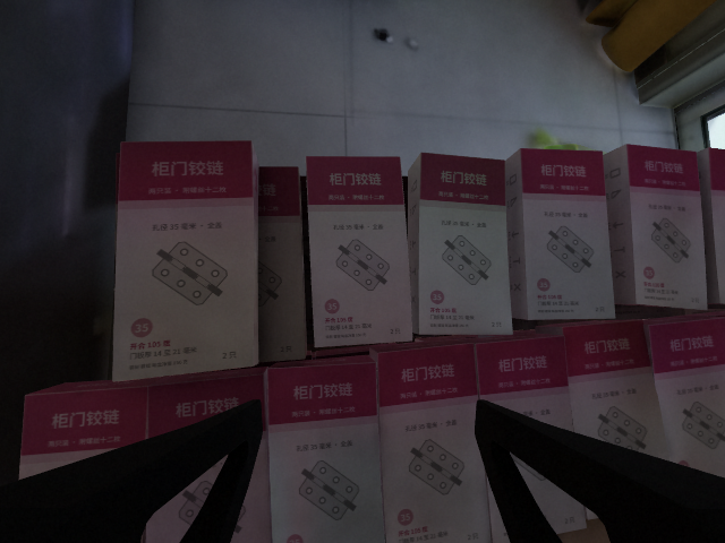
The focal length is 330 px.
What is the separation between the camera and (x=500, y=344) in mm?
216

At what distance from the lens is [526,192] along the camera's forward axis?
232 millimetres

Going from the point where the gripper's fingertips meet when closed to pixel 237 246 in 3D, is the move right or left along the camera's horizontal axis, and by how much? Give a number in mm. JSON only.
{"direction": "left", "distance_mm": 69}

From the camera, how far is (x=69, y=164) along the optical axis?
1.939ft

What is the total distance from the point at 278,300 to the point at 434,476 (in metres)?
0.145

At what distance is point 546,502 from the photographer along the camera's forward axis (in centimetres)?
21.0

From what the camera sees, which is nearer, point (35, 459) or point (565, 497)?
point (35, 459)

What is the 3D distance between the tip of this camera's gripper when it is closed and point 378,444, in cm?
10.3

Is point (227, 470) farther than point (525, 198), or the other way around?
point (525, 198)

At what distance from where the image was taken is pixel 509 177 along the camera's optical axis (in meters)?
0.250

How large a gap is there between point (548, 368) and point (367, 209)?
16.1 centimetres

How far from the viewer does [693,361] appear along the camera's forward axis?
0.764 feet

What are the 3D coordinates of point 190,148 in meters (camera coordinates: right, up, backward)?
(-0.093, 0.067, -0.177)

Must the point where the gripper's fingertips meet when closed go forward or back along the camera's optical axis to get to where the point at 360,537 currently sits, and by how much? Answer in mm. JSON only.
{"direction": "forward", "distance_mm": 72}

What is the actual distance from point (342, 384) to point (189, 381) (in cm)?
8.8

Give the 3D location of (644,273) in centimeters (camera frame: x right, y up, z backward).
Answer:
(20.2, -0.1, -23.7)

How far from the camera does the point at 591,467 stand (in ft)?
0.202

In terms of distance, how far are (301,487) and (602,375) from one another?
8.25 inches

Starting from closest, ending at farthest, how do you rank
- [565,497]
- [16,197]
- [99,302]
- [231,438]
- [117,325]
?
1. [231,438]
2. [117,325]
3. [565,497]
4. [16,197]
5. [99,302]

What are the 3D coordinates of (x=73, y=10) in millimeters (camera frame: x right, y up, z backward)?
(-527, 476, -597)

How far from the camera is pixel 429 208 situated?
0.728 ft

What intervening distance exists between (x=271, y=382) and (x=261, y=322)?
0.036 meters

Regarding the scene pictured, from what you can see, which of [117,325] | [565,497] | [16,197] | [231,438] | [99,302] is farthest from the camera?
[99,302]

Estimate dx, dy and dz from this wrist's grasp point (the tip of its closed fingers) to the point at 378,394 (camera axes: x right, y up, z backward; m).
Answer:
(0.008, -0.023, -0.083)

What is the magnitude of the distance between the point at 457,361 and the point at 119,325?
18.9 centimetres

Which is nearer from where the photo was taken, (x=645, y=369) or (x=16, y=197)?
(x=645, y=369)

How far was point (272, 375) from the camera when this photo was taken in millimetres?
195
